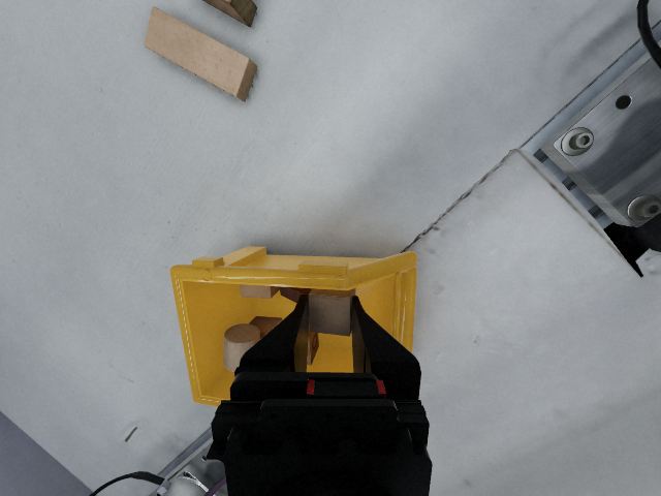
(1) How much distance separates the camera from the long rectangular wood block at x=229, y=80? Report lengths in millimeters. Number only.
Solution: 203
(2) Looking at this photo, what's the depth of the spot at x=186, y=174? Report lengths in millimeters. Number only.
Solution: 248
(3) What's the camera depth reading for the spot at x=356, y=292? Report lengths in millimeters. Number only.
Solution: 240
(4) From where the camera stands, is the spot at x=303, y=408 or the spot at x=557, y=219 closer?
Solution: spot at x=303, y=408
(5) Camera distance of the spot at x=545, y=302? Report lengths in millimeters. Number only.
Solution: 213
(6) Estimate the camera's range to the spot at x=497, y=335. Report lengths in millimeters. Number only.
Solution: 227
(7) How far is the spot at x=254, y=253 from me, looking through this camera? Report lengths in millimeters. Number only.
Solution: 228
